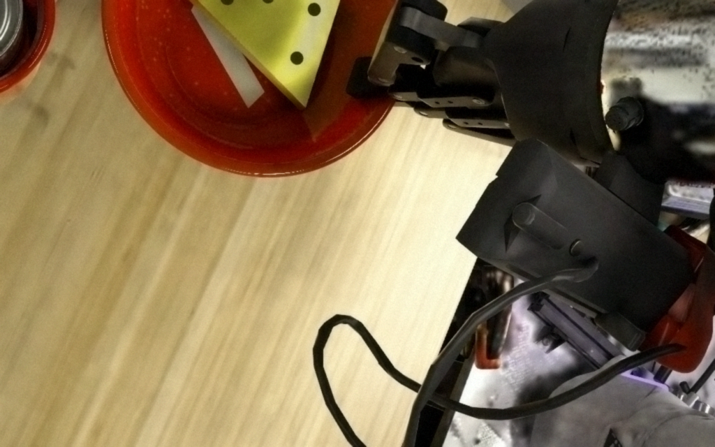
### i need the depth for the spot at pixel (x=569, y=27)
It's about 35.5 centimetres away.

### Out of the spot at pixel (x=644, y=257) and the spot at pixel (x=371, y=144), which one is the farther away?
I think the spot at pixel (x=371, y=144).

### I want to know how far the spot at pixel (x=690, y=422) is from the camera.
It's about 72.0 centimetres away.

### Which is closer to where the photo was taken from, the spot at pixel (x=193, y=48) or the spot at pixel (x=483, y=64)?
The closer one is the spot at pixel (x=483, y=64).

